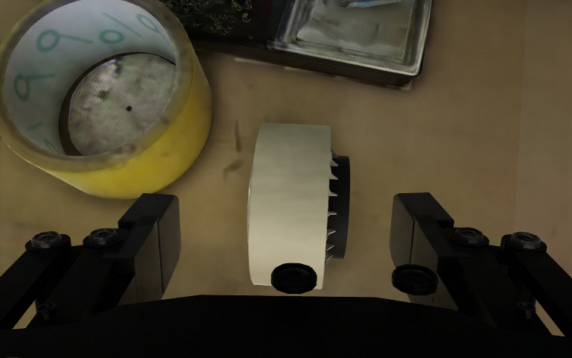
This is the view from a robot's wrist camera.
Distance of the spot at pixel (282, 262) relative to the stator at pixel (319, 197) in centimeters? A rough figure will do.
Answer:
3 cm.
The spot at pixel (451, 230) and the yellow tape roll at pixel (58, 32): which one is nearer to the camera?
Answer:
The spot at pixel (451, 230).
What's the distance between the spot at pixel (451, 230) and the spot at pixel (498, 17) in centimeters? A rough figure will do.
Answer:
21 cm.
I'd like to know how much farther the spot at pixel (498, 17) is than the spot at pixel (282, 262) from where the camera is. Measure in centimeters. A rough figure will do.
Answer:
8 cm.
